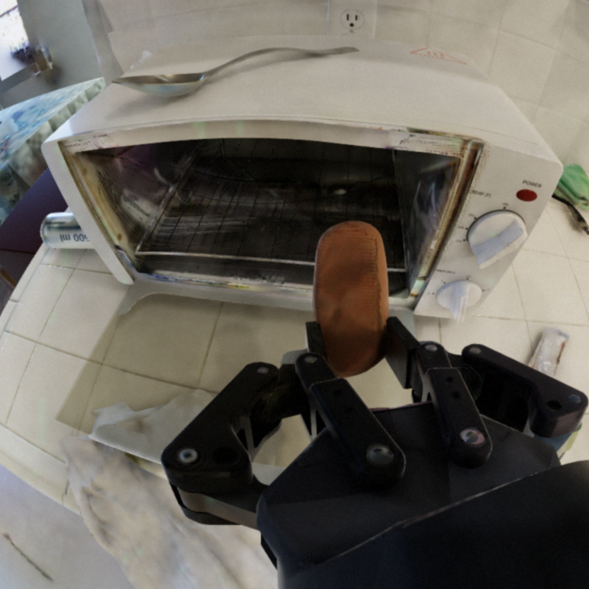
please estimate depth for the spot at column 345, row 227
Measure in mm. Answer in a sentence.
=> The camera is separated from the spot at column 345, row 227 by 167 millimetres.
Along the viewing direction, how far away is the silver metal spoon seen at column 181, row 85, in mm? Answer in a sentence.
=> The silver metal spoon seen at column 181, row 85 appears at a camera distance of 170 millimetres.
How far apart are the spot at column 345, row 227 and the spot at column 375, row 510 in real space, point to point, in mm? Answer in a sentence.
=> The spot at column 375, row 510 lies at a distance from the spot at column 345, row 227 of about 135 millimetres.
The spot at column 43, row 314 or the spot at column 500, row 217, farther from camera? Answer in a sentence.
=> Looking at the spot at column 43, row 314 and the spot at column 500, row 217, the one further back is the spot at column 43, row 314.
